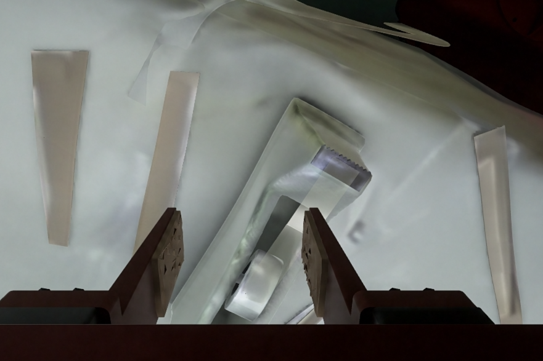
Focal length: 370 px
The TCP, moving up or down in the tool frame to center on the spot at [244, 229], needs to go 4 cm down.
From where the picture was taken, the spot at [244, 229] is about 25 cm away.
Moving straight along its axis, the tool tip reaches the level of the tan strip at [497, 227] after 16 cm.
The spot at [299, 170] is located 8 cm from the end effector's fingertips.
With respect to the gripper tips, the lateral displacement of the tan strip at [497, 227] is 22 cm right.
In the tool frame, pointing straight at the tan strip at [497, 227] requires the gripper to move down.
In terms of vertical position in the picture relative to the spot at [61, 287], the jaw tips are further up.
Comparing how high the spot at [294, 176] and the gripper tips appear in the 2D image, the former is higher.
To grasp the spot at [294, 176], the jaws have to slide right.
